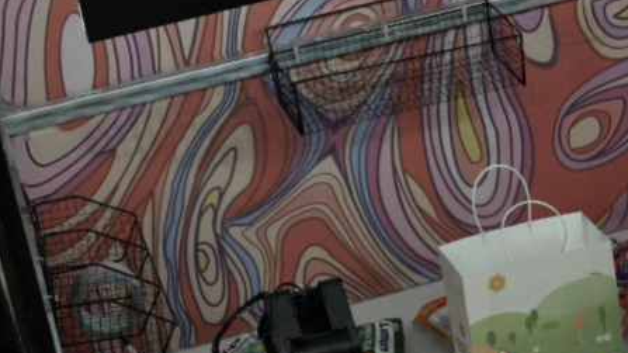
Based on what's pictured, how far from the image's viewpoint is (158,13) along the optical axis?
1.61 metres

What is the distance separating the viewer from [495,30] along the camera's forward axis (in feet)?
9.10

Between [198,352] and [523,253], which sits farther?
[198,352]

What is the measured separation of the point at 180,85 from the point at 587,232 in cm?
67.4

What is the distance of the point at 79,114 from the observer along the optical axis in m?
2.69

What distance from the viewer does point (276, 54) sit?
2734 mm

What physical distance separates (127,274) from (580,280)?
0.61 meters

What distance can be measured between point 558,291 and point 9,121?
86.9cm

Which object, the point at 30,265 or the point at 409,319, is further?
the point at 409,319

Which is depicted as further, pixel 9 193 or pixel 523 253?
pixel 523 253

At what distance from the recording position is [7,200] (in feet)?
5.35

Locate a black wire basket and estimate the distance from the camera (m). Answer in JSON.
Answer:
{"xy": [297, 124], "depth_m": 2.668}

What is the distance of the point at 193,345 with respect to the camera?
291.0 centimetres

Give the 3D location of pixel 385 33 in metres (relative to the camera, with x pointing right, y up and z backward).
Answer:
(0.111, 0.223, -2.763)

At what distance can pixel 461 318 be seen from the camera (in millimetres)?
2432

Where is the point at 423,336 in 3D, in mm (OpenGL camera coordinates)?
(171, -251, -2778)

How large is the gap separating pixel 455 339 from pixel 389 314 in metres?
0.38

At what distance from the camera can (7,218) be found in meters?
1.65
